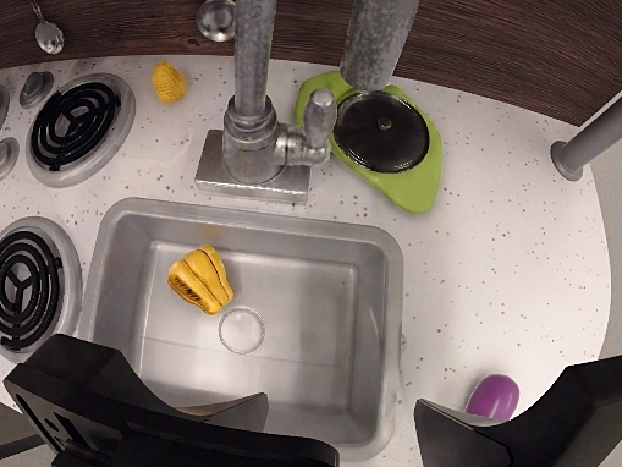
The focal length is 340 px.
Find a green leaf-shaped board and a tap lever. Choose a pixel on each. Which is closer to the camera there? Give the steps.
Green leaf-shaped board: at (409, 191), depth: about 28.0 cm
Tap lever: at (319, 115), depth: about 19.8 cm
Comparison: 19.8 < 28.0
Closer to the camera: tap lever
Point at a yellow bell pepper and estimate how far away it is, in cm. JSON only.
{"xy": [194, 276], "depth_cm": 26.1}
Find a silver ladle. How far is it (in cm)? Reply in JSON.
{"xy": [223, 25], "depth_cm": 26.5}
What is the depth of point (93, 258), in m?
0.23
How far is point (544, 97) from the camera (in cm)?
32.8
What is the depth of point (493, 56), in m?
0.29
